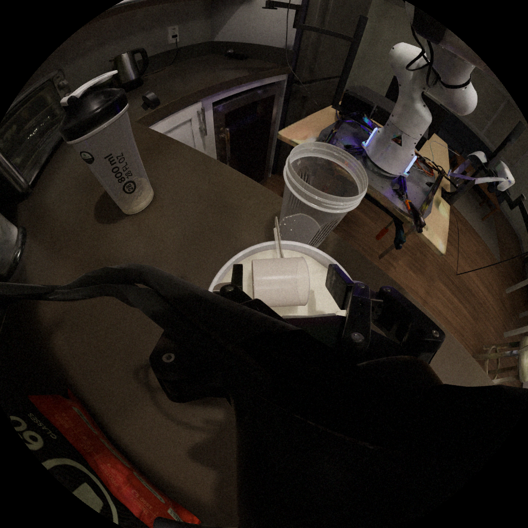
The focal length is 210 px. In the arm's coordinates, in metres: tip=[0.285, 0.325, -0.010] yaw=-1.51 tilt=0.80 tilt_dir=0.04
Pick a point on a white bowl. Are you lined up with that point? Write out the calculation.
White bowl: pixel (218, 280)
Spot straight below the gripper: (277, 285)
Gap right in the picture ≈ -0.060 m
Gap up in the picture ≈ 0.003 m
Picture right, in the arm's axes = (cos(yaw), sin(yaw)) = (cos(-1.51), sin(-1.51)) = (0.061, -0.998)
Picture up, in the arm's axes = (-sin(yaw), cos(yaw)) = (0.998, 0.061)
Move = gap right × picture right + gap up × picture up = -0.060 × (0.061, -0.998) + 0.003 × (0.998, 0.061) = (-0.001, 0.060) m
Target = tip + move = (0.285, 0.325) + (-0.001, 0.060) = (0.284, 0.385) m
Distance to move = √((-0.001)² + 0.060²) = 0.060 m
Lined up (within 0.02 m)? 0.060 ≥ 0.02, so no
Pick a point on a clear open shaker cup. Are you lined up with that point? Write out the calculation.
Clear open shaker cup: pixel (344, 182)
Spot straight below the gripper: (277, 285)
Gap right in the picture ≈ 0.087 m
Gap up in the picture ≈ 0.120 m
Picture right, in the arm's axes = (cos(yaw), sin(yaw)) = (cos(-1.51), sin(-1.51)) = (0.061, -0.998)
Picture up, in the arm's axes = (-sin(yaw), cos(yaw)) = (0.998, 0.061)
Move = gap right × picture right + gap up × picture up = 0.087 × (0.061, -0.998) + 0.120 × (0.998, 0.061) = (0.125, -0.080) m
Target = tip + move = (0.285, 0.325) + (0.125, -0.080) = (0.410, 0.245) m
Distance to move = √(0.125² + (-0.080)²) = 0.148 m
Lined up (within 0.02 m)? 0.148 ≥ 0.02, so no
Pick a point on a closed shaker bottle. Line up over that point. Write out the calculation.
Closed shaker bottle: pixel (111, 154)
Spot straight below the gripper: (277, 285)
Gap right in the picture ≈ -0.206 m
Gap up in the picture ≈ 0.141 m
Picture right, in the arm's axes = (cos(yaw), sin(yaw)) = (cos(-1.51), sin(-1.51)) = (0.061, -0.998)
Picture up, in the arm's axes = (-sin(yaw), cos(yaw)) = (0.998, 0.061)
Move = gap right × picture right + gap up × picture up = -0.206 × (0.061, -0.998) + 0.141 × (0.998, 0.061) = (0.128, 0.214) m
Target = tip + move = (0.285, 0.325) + (0.128, 0.214) = (0.413, 0.539) m
Distance to move = √(0.128² + 0.214²) = 0.249 m
Lined up before moving (within 0.02 m)? 0.249 ≥ 0.02, so no
